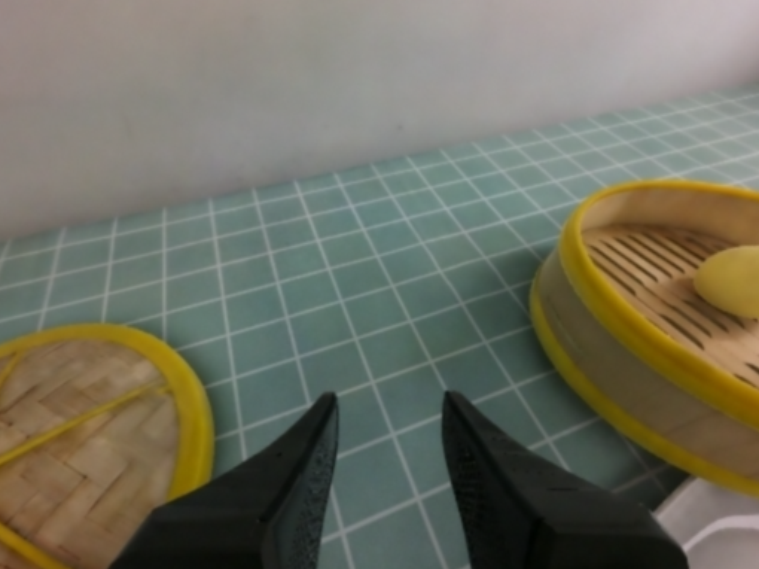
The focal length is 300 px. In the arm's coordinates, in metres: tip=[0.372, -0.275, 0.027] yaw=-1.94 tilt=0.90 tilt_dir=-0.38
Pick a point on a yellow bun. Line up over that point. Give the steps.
Yellow bun: at (738, 288)
Spot straight below the gripper: (382, 452)
Error right in the picture ≈ 0.218 m
Error up in the picture ≈ 0.084 m
Picture right, in the arm's axes = (cos(yaw), sin(yaw)) = (cos(-1.94), sin(-1.94)) = (-0.361, -0.933)
Picture up, in the arm's axes = (-sin(yaw), cos(yaw)) = (0.933, -0.361)
Move = error right × picture right + error up × picture up = 0.218 × (-0.361, -0.933) + 0.084 × (0.933, -0.361) = (0.000, -0.234) m
New position = tip + move = (0.372, -0.275) + (0.000, -0.234) = (0.372, -0.509) m
Length of the move = √(0.000² + (-0.234)²) = 0.234 m
Lined up before moving (within 0.02 m)? 0.234 ≥ 0.02, so no
